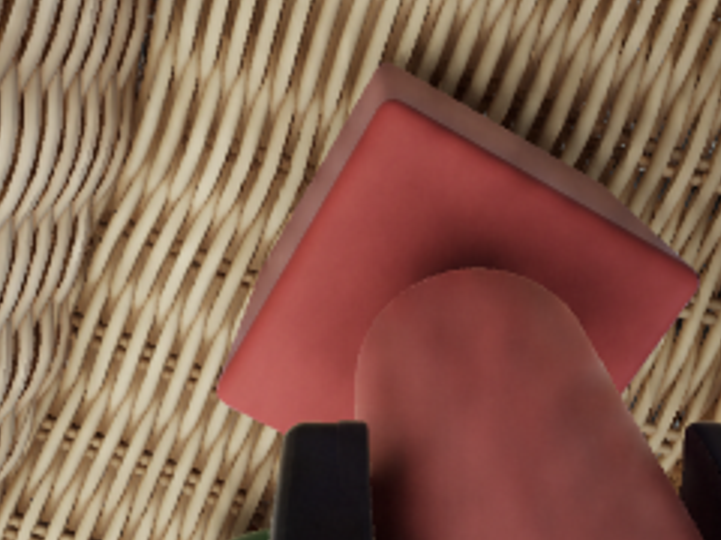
Query: Ranking the spot at pixel <614, 457> and the spot at pixel <157, 145> by distance from the camera, which comes out farther?
1) the spot at pixel <614, 457>
2) the spot at pixel <157, 145>
Result: 2)
Query: From this vantage point, how far off is the spot at pixel <331, 361>?
1) 11.7 centimeters
2) 6.4 centimeters
3) 38.5 centimeters
4) 21.2 centimeters
Result: 1)
Query: Please tell me the depth of the spot at pixel <181, 370> as seen from the camera.
1) 17.4 centimeters
2) 8.4 centimeters
3) 36.2 centimeters
4) 75.1 centimeters
Result: 1)
Query: Now find how far the spot at pixel <331, 361> is from the spot at pixel <614, 457>.
1) 5.7 centimeters
2) 12.0 centimeters
3) 25.3 centimeters
Result: 1)
